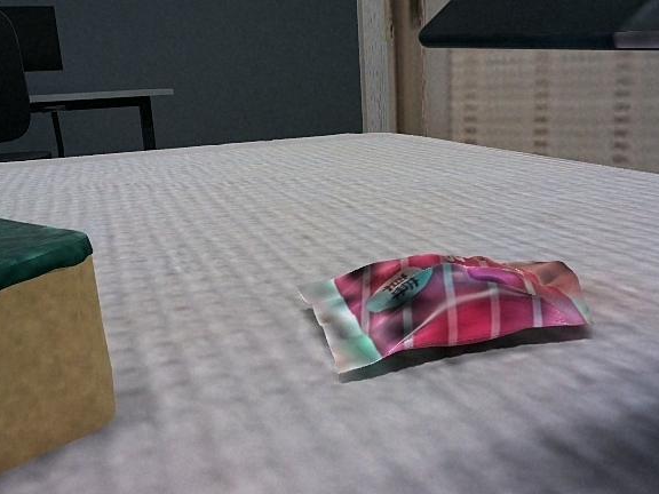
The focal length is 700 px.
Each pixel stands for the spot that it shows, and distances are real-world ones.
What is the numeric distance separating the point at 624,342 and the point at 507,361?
2.5cm

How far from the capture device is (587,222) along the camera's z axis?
24.0 centimetres

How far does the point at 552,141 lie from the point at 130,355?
502 mm

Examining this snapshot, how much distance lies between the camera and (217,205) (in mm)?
315

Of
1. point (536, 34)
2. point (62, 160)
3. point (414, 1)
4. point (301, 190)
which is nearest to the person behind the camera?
point (536, 34)

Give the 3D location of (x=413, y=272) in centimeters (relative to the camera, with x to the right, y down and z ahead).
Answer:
(1.8, 0.6, 15.0)

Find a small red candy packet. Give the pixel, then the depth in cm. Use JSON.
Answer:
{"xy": [461, 299], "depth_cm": 13.6}

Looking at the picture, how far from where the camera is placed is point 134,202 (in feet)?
1.10

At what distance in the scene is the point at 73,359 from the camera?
0.11 m

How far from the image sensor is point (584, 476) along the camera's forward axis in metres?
0.09

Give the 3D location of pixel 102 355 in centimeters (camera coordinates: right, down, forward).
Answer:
(-3.7, 1.8, 11.8)

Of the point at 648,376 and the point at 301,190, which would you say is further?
the point at 301,190

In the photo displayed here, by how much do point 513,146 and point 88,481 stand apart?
55.1 centimetres

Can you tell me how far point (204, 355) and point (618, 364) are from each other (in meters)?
0.08

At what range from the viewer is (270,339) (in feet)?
0.49

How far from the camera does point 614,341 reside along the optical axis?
13.8cm

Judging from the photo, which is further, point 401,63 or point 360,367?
point 401,63

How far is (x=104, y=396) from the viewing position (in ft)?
0.39
